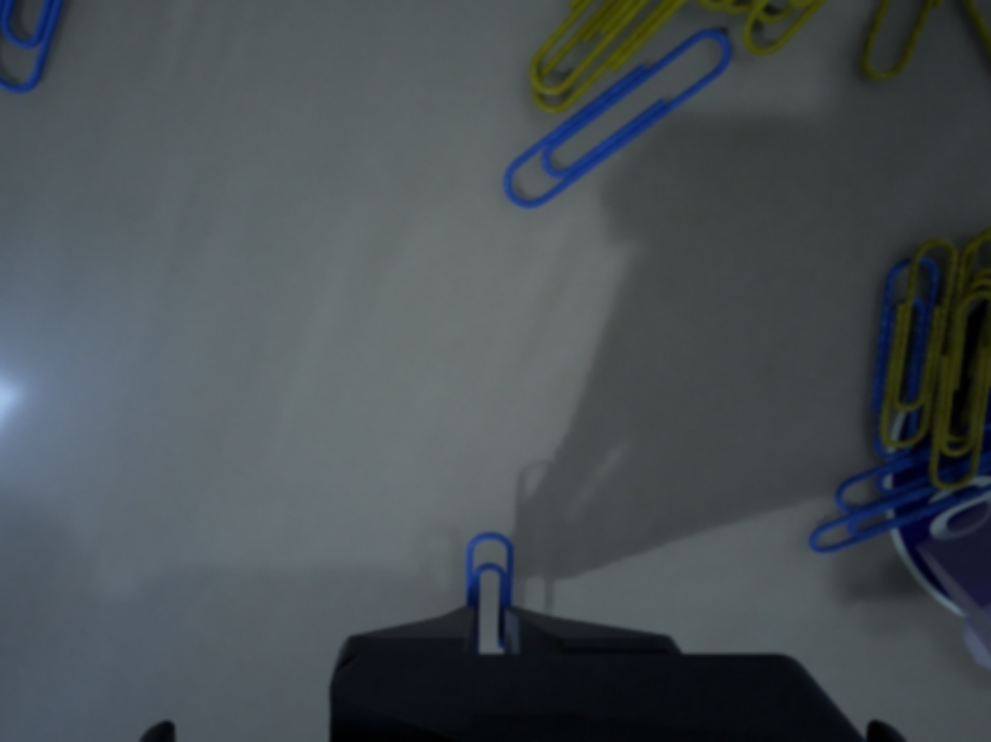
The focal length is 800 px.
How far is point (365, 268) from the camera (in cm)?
17.4
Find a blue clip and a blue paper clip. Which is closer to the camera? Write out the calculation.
Blue clip: pixel (636, 125), depth ≈ 15.8 cm
Blue paper clip: pixel (506, 579), depth ≈ 18.9 cm
Comparison: 15.8 < 18.9
Answer: blue clip
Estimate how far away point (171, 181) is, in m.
0.166
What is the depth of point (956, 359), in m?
0.177
